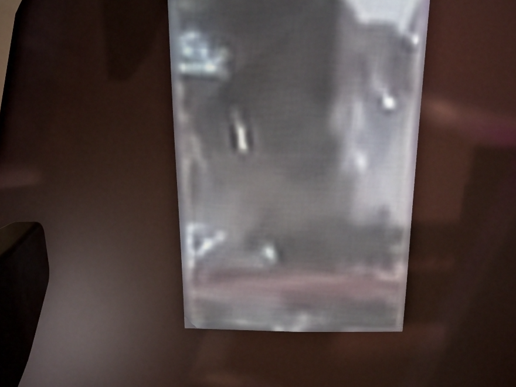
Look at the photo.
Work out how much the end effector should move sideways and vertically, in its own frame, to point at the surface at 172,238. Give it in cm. You'd move 2.6 cm to the left and 1.4 cm down.
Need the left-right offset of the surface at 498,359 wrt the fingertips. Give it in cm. Estimate: 4.9 cm to the right.
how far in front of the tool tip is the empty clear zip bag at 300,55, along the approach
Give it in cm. About 2.9 cm, forward only.
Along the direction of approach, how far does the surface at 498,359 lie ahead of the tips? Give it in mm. Still 32 mm.
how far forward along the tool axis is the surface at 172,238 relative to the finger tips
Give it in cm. The surface at 172,238: 3.1 cm.
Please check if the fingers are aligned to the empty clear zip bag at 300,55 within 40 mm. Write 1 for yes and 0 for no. 1
